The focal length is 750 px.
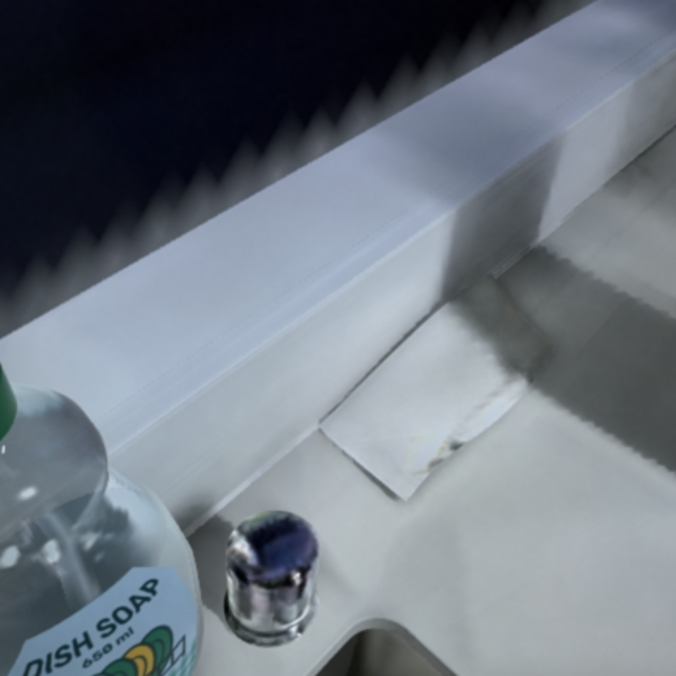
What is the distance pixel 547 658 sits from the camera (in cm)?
37.4

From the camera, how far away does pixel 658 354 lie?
51.1cm

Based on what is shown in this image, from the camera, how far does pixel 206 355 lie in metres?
0.363

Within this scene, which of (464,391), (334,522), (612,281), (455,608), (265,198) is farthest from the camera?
(612,281)

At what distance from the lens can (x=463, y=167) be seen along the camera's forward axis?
475mm

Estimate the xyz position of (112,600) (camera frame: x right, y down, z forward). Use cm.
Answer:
(-7.8, 9.1, 26.6)

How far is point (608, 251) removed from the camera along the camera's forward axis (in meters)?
0.581

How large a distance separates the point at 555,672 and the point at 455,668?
4.9 cm

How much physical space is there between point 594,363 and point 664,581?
151mm

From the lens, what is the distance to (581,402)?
1.578 feet

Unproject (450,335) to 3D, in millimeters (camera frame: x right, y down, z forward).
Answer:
(74, -2, 490)

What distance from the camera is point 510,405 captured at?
1.560 feet

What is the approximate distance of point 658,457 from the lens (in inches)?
17.91

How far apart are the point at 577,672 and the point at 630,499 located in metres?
0.109

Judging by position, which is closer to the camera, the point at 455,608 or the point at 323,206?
the point at 455,608

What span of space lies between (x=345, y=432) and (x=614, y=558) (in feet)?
0.542

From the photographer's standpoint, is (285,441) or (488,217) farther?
(488,217)
